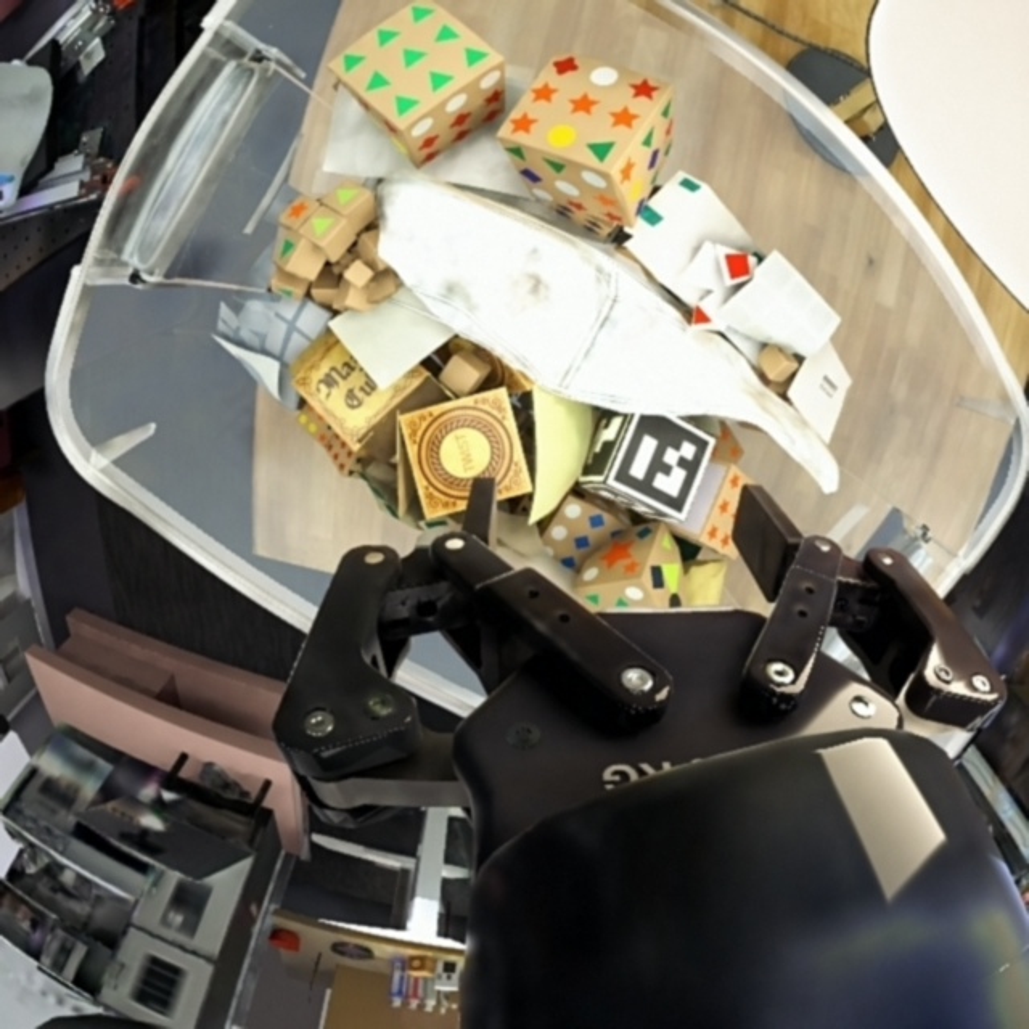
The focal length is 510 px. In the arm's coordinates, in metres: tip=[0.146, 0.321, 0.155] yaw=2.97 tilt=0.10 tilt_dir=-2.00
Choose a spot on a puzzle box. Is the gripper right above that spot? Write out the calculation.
Puzzle box: at (447, 465)
Where the gripper would land: (573, 408)
Gap right in the picture ≈ -0.070 m
Gap up in the picture ≈ -0.021 m
Picture right, in the arm's axes = (cos(yaw), sin(yaw)) = (cos(2.97), sin(2.97)) = (-0.985, 0.171)
Picture up, in the arm's axes = (-sin(yaw), cos(yaw)) = (-0.171, -0.985)
Move = gap right * picture right + gap up * picture up = -0.070 * (-0.985, 0.171) + (-0.021) * (-0.171, -0.985) = (0.073, 0.009) m
New position = tip + move = (0.146, 0.321) + (0.073, 0.009) = (0.219, 0.330) m
Distance to move = sqrt(0.073^2 + 0.009^2) = 0.074 m
Lined up (within 0.02 m)? 0.074 >= 0.02, so no
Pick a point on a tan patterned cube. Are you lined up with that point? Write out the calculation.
Tan patterned cube: at (568, 142)
Where the gripper would land: (573, 408)
Gap right in the picture ≈ -0.014 m
Gap up in the picture ≈ 0.133 m
Picture right, in the arm's axes = (cos(yaw), sin(yaw)) = (cos(2.97), sin(2.97)) = (-0.985, 0.171)
Picture up, in the arm's axes = (-sin(yaw), cos(yaw)) = (-0.171, -0.985)
Move = gap right * picture right + gap up * picture up = -0.014 * (-0.985, 0.171) + 0.133 * (-0.171, -0.985) = (-0.009, -0.133) m
New position = tip + move = (0.146, 0.321) + (-0.009, -0.133) = (0.137, 0.188) m
Distance to move = sqrt((-0.009)^2 + (-0.133)^2) = 0.133 m
Lined up (within 0.02 m)? 0.133 >= 0.02, so no
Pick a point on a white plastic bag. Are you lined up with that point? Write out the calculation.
White plastic bag: at (468, 251)
Where the gripper would land: (573, 408)
Gap right in the picture ≈ -0.055 m
Gap up in the picture ≈ 0.086 m
Picture right, in the arm's axes = (cos(yaw), sin(yaw)) = (cos(2.97), sin(2.97)) = (-0.985, 0.171)
Picture up, in the arm's axes = (-sin(yaw), cos(yaw)) = (-0.171, -0.985)
Move = gap right * picture right + gap up * picture up = -0.055 * (-0.985, 0.171) + 0.086 * (-0.171, -0.985) = (0.039, -0.094) m
New position = tip + move = (0.146, 0.321) + (0.039, -0.094) = (0.185, 0.227) m
Distance to move = sqrt(0.039^2 + (-0.094)^2) = 0.102 m
Lined up (within 0.02 m)? 0.102 >= 0.02, so no
